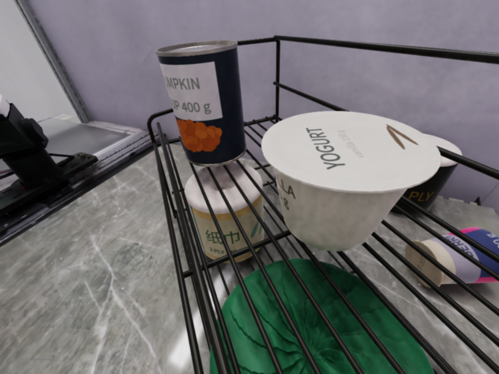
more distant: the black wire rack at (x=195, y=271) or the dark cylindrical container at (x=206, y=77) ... dark cylindrical container
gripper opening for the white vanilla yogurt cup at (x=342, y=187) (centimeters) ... 10
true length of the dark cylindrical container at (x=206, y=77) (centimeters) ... 13
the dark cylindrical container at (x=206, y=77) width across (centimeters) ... 7
